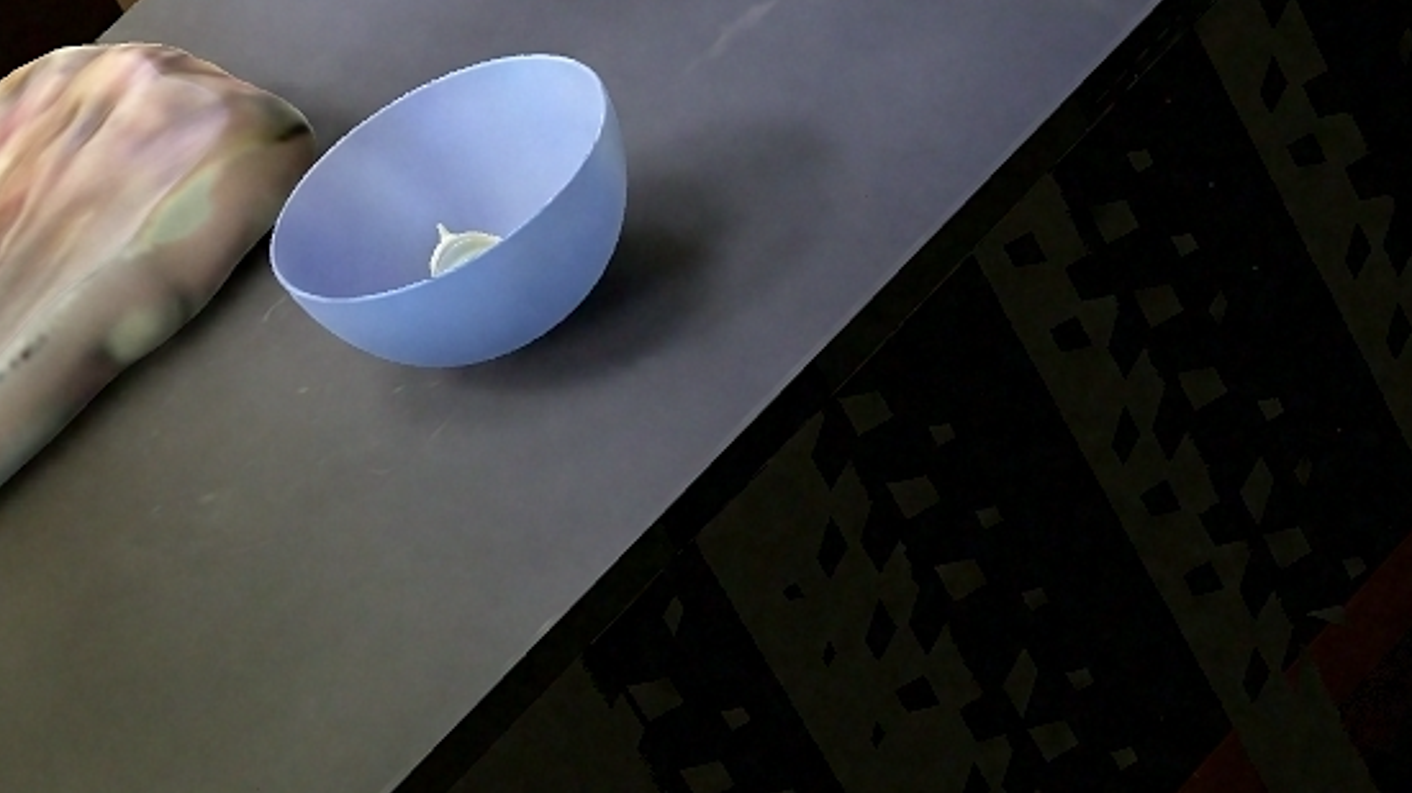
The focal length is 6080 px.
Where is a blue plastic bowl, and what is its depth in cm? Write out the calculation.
Pixel: (368, 227)
Endpoints: (299, 302), (623, 140)
Apparent span = √((623 - 299)² + (302 - 140)²) = 362 px
Physical span ≈ 14.3 cm
Distance = focal length × physical span / apparent span = 6080 × 14.3 / 362 = 240.2 cm
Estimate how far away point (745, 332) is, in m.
2.357
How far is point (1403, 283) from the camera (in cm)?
251.1
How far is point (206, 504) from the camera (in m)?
2.448
